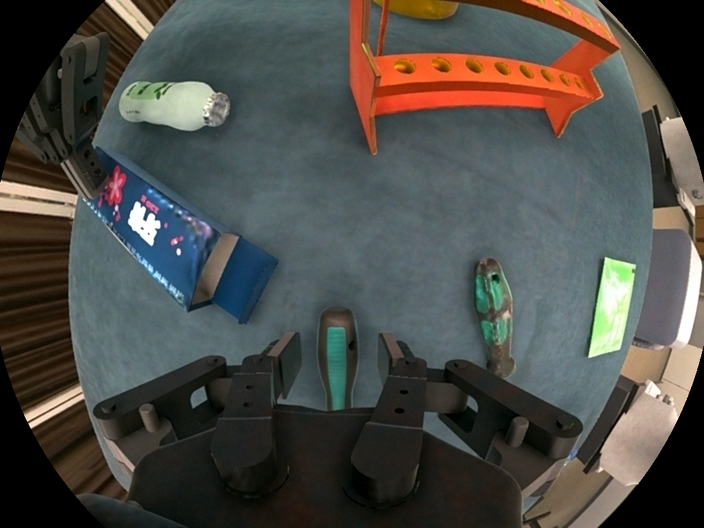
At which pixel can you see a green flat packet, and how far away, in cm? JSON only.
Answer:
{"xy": [618, 279], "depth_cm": 14.9}

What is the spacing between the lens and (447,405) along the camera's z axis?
0.260 feet

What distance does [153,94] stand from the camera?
0.359ft

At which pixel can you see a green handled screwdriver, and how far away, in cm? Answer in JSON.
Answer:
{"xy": [488, 273], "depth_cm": 13.4}

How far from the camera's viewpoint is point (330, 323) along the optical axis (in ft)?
0.429

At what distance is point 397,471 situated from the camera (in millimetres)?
30

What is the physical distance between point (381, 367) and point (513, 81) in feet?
0.563

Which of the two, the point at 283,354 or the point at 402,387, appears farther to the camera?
the point at 283,354

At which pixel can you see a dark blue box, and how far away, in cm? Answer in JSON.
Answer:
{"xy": [242, 276], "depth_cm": 14.9}

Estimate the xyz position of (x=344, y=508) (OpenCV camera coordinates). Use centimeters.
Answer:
(-0.1, 4.2, 2.8)

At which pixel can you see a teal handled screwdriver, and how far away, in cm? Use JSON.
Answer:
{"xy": [339, 331], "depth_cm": 13.0}

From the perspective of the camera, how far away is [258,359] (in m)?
0.087

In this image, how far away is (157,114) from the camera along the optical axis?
0.385ft

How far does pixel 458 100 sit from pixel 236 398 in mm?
208

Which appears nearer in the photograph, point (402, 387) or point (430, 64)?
point (402, 387)

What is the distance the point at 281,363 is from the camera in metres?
0.096

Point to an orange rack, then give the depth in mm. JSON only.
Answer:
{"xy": [557, 81], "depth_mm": 88}

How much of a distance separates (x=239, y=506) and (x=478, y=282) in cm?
15.4

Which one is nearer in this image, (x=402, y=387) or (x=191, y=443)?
(x=191, y=443)

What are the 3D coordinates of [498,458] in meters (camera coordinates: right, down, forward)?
(0.038, 0.050, 0.042)

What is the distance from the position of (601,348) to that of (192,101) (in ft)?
1.356

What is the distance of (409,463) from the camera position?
32 mm
